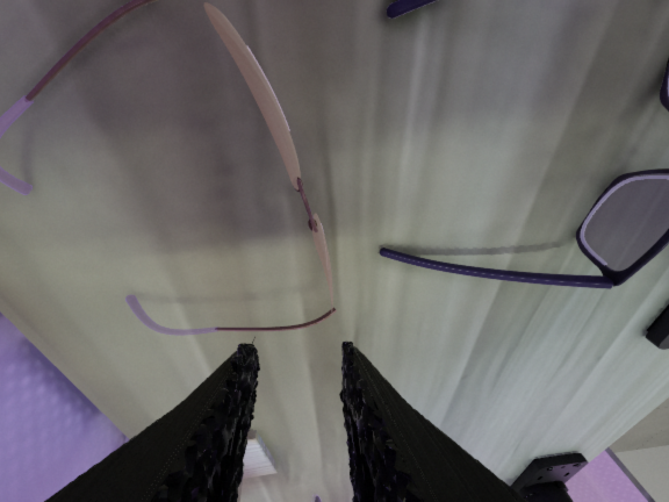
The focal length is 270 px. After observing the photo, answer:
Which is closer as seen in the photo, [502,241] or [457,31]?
[457,31]

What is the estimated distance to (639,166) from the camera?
0.164 metres

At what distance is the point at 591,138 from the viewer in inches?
5.90

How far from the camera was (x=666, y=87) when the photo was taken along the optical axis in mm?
137

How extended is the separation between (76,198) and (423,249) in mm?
188

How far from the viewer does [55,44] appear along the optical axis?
3.60 inches

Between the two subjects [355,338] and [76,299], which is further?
[355,338]

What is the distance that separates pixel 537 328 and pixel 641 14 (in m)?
0.198

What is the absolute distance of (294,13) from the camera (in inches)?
3.95

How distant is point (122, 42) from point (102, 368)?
0.214 metres

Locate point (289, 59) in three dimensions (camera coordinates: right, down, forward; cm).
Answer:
(-1.9, -7.6, 10.8)

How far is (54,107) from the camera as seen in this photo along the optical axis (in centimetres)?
10.1

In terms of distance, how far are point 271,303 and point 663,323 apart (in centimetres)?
31.2

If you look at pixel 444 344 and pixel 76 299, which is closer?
pixel 76 299

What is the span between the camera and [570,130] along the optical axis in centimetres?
14.5

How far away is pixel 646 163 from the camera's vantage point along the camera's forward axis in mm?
163

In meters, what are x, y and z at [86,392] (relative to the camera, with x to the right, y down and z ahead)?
(-0.200, 0.113, 0.202)
